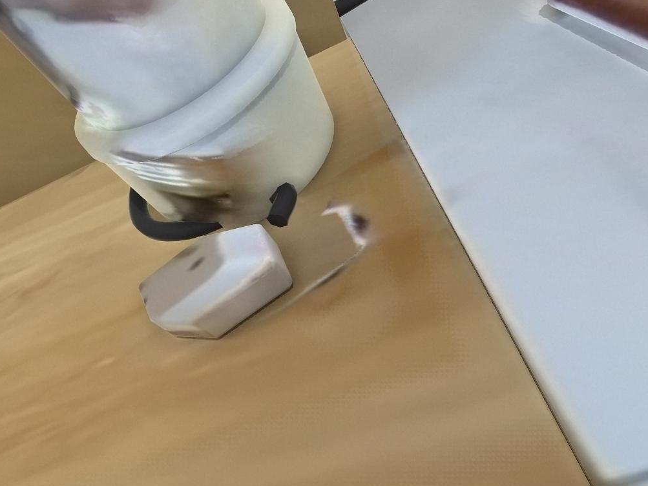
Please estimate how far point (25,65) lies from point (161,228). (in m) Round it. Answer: 0.17 meters.
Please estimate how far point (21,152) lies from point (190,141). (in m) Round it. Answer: 0.24 meters.
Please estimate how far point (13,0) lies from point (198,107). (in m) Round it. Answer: 0.07 meters.
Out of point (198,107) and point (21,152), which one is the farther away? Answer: Point (21,152).
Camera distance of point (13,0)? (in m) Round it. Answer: 0.16 meters.
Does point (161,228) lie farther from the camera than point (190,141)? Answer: Yep.
